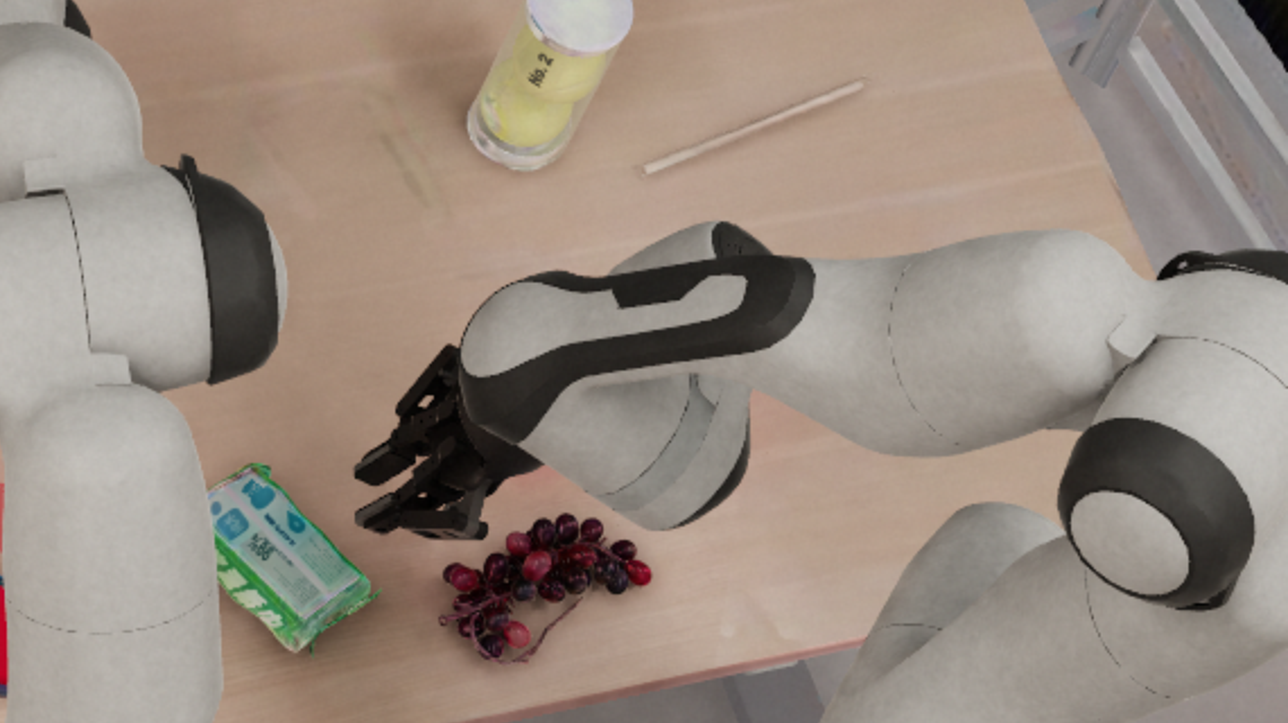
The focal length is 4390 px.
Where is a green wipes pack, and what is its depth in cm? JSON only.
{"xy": [254, 538], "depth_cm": 286.9}
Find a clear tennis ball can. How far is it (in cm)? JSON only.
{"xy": [529, 132], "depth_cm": 307.7}
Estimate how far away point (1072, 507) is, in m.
2.230
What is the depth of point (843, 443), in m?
3.057
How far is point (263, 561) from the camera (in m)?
2.861
